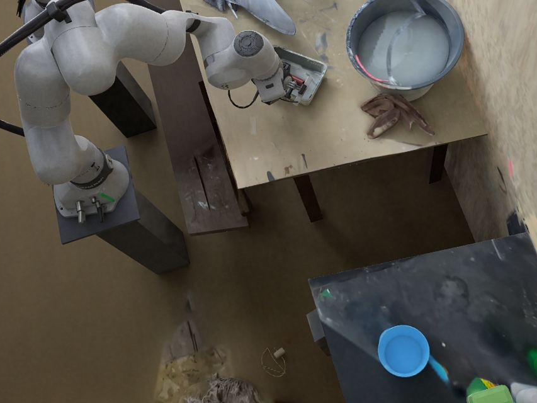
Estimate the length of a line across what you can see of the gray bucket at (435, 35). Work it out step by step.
Actual size ≈ 29.4 cm
Endpoints: (346, 50), (462, 50)
Size in pixels = 462 - 346 = 116 px
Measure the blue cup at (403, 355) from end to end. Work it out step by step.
Actual size ≈ 12.3 cm
Endpoints: (403, 325), (403, 377)
Size in pixels = 377 - 325 = 52 px
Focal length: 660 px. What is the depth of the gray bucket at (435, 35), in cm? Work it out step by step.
Depth = focal length × actual size / size in pixels = 660 × 29.4 / 116 = 167.3 cm
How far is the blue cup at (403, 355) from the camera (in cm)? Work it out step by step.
Depth = focal length × actual size / size in pixels = 660 × 12.3 / 52 = 156.1 cm
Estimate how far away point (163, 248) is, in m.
2.296
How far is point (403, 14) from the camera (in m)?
1.807
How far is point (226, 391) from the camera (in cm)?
233.4
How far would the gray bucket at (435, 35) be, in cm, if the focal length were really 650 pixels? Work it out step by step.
Depth = focal length × actual size / size in pixels = 650 × 29.4 / 116 = 164.7 cm
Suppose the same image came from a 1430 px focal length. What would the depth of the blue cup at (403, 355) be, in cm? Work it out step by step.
Depth = focal length × actual size / size in pixels = 1430 × 12.3 / 52 = 338.2 cm
